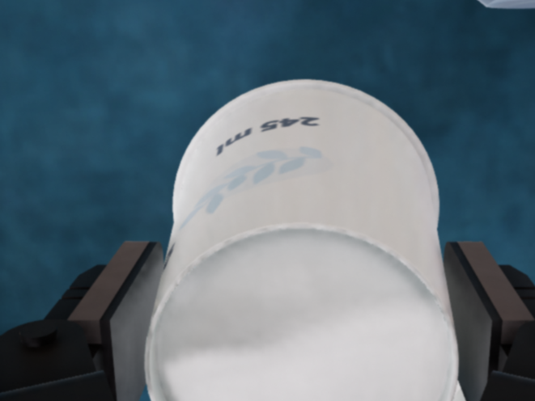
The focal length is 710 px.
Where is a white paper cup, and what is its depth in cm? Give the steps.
Position in the image: (333, 212)
Edges: (158, 287), (441, 258)
Span in pixels = sqrt((441 - 158)**2 + (287 - 258)**2) = 284 px
Physical span ~ 5.0 cm
Depth = focal length * physical span / span in pixels = 710 * 5.0 / 284 = 12.5 cm
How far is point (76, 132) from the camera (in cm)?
27.9
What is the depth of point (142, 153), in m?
0.28
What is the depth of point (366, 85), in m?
0.27
